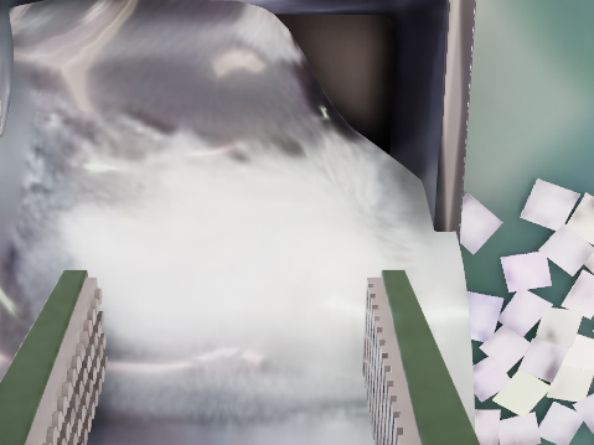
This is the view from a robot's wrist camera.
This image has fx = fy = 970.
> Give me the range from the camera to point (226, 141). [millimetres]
237
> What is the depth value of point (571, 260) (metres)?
0.292
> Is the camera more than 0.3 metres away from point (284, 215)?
No
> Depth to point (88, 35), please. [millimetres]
230
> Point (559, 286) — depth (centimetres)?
29.6
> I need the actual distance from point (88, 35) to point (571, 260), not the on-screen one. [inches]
6.2
